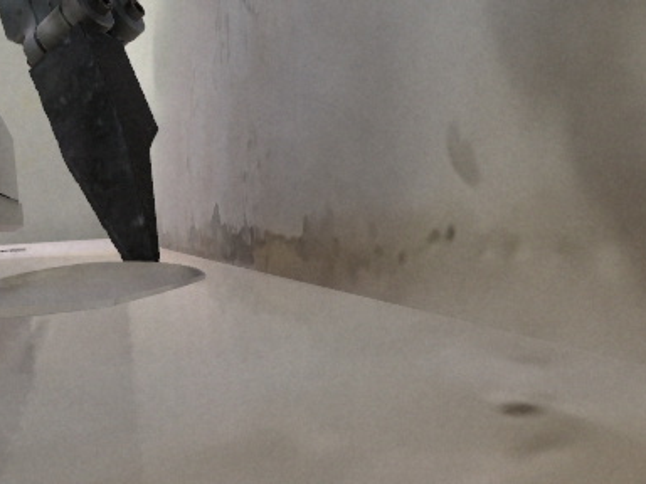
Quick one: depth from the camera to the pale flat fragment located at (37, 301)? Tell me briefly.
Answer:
Somewhere near 57 mm.
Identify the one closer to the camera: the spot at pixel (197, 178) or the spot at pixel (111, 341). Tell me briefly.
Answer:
Should be the spot at pixel (111, 341).
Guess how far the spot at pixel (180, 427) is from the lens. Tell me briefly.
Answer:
Close to 88 mm.
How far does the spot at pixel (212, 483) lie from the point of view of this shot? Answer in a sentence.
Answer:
I'd say 69 mm.
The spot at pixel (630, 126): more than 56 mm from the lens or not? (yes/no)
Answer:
yes
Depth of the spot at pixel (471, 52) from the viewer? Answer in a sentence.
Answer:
I'd estimate 154 mm.
